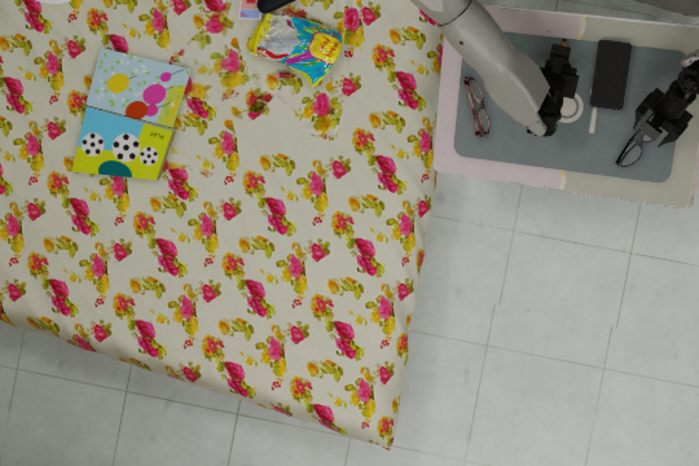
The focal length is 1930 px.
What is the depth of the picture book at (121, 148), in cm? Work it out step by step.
True size: about 22.3 cm
Edges: (79, 138), (165, 160)
Apparent size = sqrt((165 - 79)^2 + (160 - 138)^2) = 89 px
Depth = focal length * true size / apparent size = 1930 * 22.3 / 89 = 483.6 cm
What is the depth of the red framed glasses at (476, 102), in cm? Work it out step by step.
True size: about 13.7 cm
Edges: (471, 77), (484, 135)
Apparent size = sqrt((484 - 471)^2 + (135 - 77)^2) = 59 px
Depth = focal length * true size / apparent size = 1930 * 13.7 / 59 = 448.2 cm
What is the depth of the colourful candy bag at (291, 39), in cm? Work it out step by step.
True size: about 21.5 cm
Edges: (260, 22), (334, 64)
Apparent size = sqrt((334 - 260)^2 + (64 - 22)^2) = 85 px
Depth = focal length * true size / apparent size = 1930 * 21.5 / 85 = 488.2 cm
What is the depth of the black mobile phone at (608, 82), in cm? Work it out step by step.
True size: about 15.3 cm
Edges: (605, 108), (615, 41)
Apparent size = sqrt((615 - 605)^2 + (108 - 41)^2) = 68 px
Depth = focal length * true size / apparent size = 1930 * 15.3 / 68 = 434.2 cm
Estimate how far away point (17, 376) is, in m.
5.168
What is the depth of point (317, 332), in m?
4.668
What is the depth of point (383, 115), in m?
4.641
